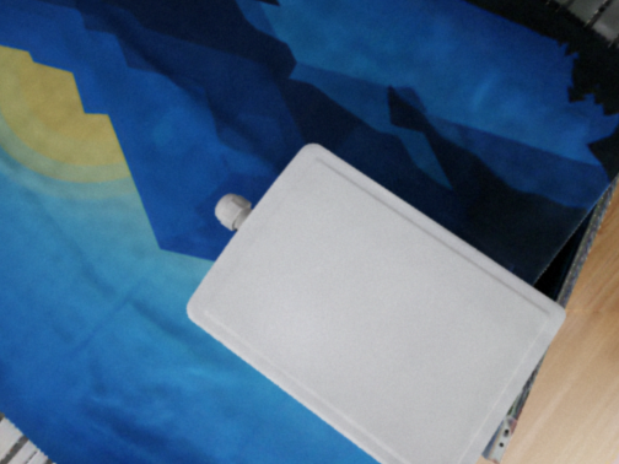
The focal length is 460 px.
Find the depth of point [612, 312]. 1258 millimetres
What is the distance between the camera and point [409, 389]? 334 millimetres
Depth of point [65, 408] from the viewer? 532 millimetres
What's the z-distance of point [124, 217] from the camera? 567 millimetres
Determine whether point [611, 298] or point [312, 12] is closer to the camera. point [312, 12]
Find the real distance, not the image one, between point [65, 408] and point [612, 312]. 1327 millimetres
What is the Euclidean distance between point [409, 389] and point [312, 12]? 488 millimetres
